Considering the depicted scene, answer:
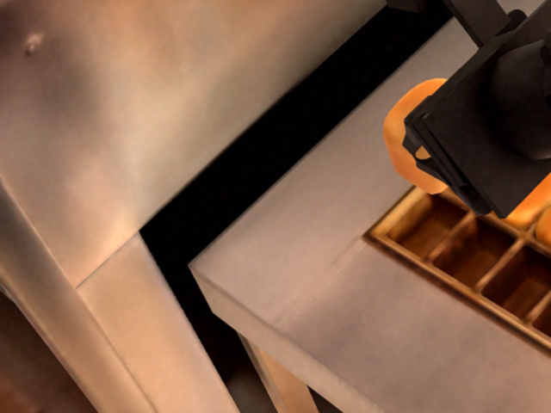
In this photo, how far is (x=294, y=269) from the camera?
2.952 feet

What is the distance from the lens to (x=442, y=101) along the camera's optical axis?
53.9 cm

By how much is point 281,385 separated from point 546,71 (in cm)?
61.9

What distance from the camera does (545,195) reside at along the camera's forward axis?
34.25 inches

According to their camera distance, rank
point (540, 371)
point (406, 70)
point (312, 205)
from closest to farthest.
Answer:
point (540, 371) → point (312, 205) → point (406, 70)

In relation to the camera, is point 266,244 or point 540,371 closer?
point 540,371

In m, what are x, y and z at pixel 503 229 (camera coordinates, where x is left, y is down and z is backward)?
(-0.180, 0.018, -0.874)

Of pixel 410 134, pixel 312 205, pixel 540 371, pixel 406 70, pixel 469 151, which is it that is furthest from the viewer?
pixel 406 70

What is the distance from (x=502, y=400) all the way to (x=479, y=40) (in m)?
0.338

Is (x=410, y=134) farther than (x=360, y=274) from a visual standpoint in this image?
No

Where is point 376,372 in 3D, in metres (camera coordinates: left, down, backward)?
(-0.075, 0.123, -0.822)

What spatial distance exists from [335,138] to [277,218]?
3.78 inches

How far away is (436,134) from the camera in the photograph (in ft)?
1.775

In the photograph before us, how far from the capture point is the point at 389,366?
0.823m

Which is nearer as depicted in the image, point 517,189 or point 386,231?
point 517,189

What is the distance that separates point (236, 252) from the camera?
3.038 feet

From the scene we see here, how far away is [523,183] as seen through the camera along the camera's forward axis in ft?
1.813

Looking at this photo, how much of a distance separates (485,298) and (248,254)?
0.202m

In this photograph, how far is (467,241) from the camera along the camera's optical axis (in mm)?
895

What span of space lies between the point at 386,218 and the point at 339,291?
76 mm

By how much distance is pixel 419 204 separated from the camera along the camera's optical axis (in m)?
0.916

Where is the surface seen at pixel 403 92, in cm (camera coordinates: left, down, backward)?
(-11.5, -10.2, -99.3)

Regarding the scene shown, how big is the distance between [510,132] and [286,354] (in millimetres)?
412
